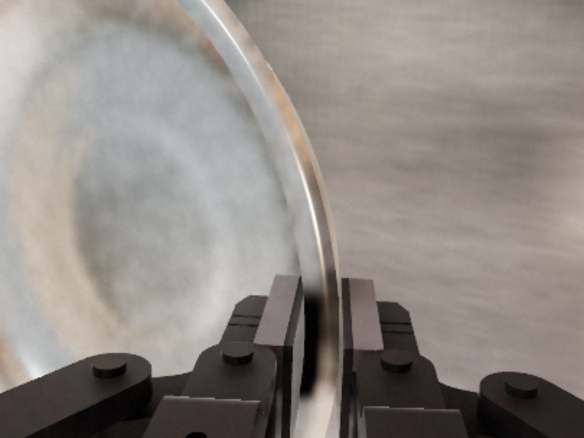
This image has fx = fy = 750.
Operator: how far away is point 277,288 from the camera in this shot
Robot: 147 millimetres or so.
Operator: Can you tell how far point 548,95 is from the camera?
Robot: 214 millimetres, roughly.
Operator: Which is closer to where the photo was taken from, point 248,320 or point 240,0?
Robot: Pretty sure it's point 248,320.
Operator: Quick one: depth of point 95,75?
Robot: The camera is 208 millimetres from point 95,75.
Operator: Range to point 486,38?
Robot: It's about 219 millimetres away.
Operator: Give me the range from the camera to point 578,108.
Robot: Its depth is about 211 millimetres.
